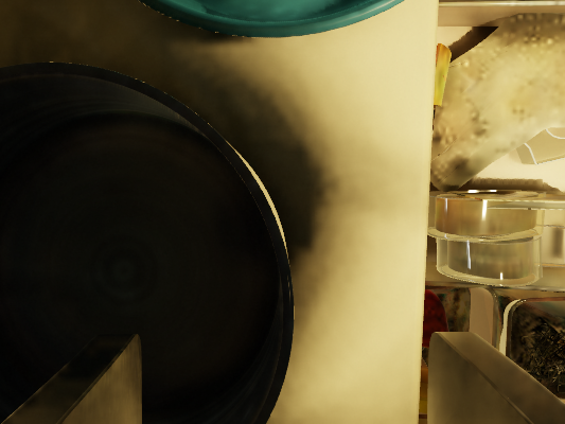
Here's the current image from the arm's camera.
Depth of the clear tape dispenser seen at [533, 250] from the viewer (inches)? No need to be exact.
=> 12 inches.
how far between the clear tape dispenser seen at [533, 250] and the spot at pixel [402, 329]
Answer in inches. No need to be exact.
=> 6 inches.
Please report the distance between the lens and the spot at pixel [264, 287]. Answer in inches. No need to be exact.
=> 7 inches.
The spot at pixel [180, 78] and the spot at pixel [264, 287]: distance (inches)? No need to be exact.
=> 3 inches.
